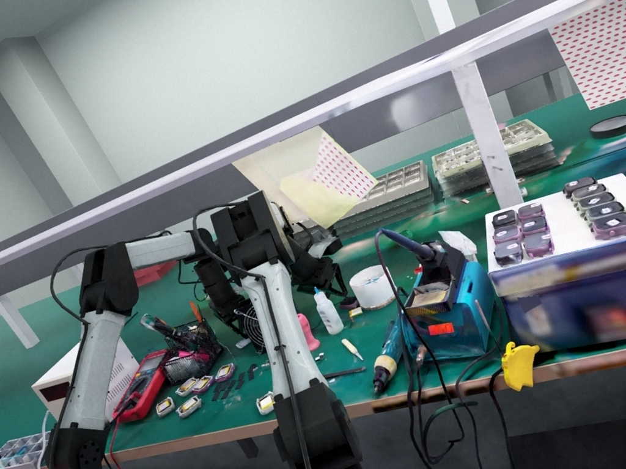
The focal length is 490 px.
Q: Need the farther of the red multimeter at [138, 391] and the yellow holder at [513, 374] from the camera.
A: the red multimeter
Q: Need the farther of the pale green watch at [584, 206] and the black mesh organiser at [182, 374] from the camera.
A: the black mesh organiser
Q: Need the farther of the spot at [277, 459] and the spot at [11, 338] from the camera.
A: the spot at [11, 338]
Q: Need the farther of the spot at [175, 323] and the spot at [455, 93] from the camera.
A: the spot at [175, 323]
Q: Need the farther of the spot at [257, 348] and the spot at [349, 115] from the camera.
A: the spot at [349, 115]
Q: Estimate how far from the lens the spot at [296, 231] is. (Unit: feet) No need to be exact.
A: 5 ft
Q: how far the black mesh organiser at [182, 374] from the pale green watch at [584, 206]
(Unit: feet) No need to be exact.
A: 3 ft
